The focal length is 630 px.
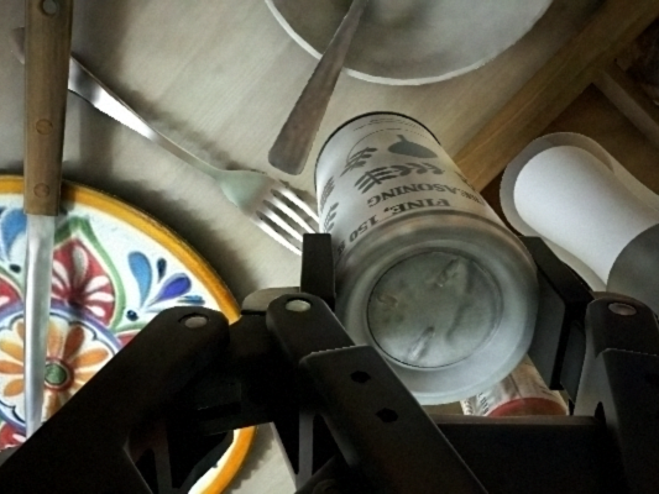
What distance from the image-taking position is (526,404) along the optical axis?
1.073ft

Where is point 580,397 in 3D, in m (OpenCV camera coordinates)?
(0.045, 0.027, 0.115)

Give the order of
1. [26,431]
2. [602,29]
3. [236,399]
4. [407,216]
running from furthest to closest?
[26,431]
[602,29]
[407,216]
[236,399]

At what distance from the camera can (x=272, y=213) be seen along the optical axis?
1.191 feet

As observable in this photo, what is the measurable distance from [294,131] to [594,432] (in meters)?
0.211

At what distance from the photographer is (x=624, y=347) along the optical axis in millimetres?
107

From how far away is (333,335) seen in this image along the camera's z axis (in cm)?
10.7

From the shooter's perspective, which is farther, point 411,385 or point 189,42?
point 189,42

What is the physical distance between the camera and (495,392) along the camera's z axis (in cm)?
34.5

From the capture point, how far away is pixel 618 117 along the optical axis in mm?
337

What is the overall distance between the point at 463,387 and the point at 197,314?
69 mm

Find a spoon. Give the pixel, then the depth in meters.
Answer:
(299, 137), 0.281 meters

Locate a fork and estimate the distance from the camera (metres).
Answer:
(254, 192), 0.361 metres

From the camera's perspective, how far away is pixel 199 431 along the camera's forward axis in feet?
0.373

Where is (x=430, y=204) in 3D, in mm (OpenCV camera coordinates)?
(22, -9, 141)

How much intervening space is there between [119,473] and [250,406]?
0.040 m

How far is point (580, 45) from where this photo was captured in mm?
311

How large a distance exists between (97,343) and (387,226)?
1.011ft
